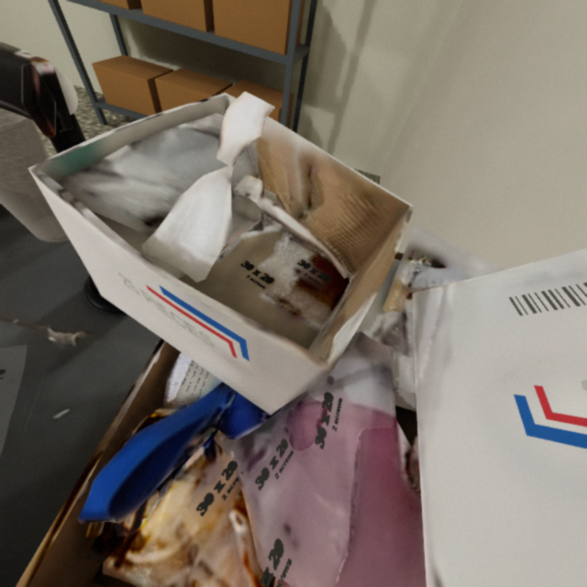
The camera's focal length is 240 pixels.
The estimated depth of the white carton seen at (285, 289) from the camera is 16.9 cm.
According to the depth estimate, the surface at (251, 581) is 10.9 cm from the camera.
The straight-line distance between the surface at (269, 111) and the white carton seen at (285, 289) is 10.0 cm.
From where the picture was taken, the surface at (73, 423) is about 20.5 cm away.
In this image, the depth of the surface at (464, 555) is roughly 6.6 cm.
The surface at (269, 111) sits 10.1 cm from the camera.
